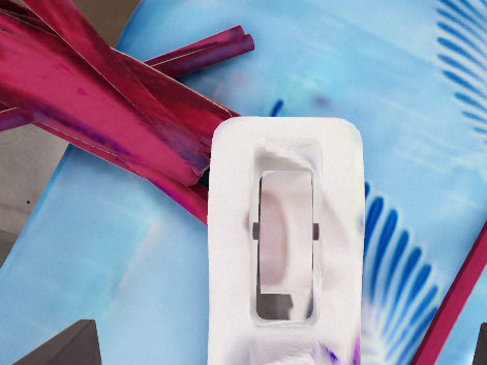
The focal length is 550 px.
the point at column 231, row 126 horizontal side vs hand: left
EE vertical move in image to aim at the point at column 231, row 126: up
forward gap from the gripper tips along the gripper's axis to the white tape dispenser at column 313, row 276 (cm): 8.0
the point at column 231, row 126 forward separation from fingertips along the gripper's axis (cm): 8.4
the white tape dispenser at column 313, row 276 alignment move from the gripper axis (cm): right: 1.0, down: 4.4
